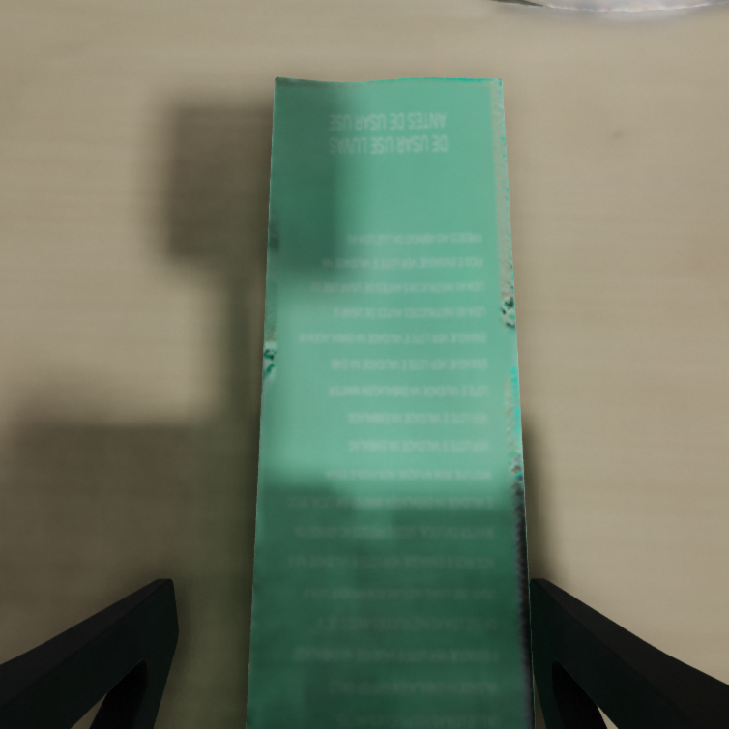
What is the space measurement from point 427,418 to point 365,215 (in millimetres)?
41

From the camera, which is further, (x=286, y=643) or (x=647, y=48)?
(x=647, y=48)

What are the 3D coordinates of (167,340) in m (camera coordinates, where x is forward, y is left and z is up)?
(0.129, 0.048, 0.006)

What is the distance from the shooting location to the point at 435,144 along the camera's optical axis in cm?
10.4

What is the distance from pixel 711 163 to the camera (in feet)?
0.444

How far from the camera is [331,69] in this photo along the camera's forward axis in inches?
5.62

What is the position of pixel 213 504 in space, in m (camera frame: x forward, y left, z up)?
(0.122, 0.035, -0.032)

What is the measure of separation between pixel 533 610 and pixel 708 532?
0.049 metres

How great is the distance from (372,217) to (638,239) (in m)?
0.074

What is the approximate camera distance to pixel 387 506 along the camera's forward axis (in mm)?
92

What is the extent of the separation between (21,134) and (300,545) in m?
0.133

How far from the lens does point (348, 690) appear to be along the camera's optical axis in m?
0.087

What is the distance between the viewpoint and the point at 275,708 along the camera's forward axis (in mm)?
86

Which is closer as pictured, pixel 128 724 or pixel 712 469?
pixel 128 724

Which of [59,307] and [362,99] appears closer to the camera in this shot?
[362,99]

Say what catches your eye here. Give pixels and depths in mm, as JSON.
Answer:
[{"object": "green box", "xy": [378, 461], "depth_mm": 93}]

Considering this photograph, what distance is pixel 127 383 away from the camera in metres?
0.128

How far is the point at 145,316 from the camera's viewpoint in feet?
0.429
